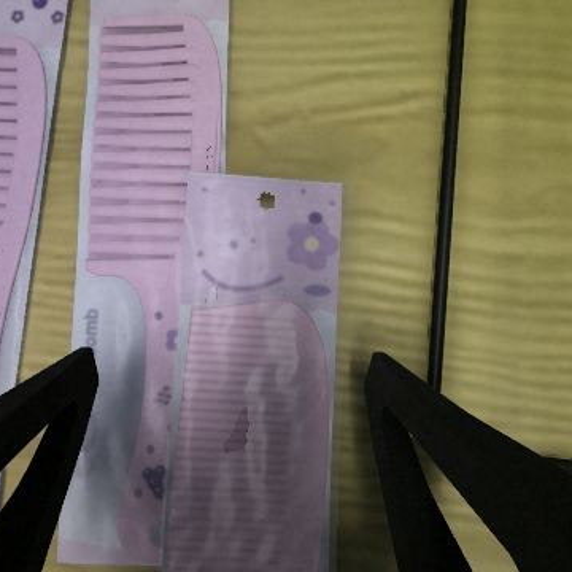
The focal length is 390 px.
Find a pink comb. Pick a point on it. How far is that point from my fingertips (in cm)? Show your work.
Where the fingertips would meet: pixel (231, 366), depth ≈ 11.2 cm
Pink comb: pixel (274, 377), depth ≈ 13.8 cm
Ahead = object depth − fingertip depth = 13.8 − 11.2 = 2.6 cm
Right of the fingertips ≈ 1.4 cm
Down from the fingertips ≈ 1.0 cm
Total distance = √(ahead² + right² + down²) = √(2.6² + 1.4² + 1.0²) = 3.1 cm
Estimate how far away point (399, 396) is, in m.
0.090
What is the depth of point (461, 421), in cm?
7.2
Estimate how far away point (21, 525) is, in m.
0.086
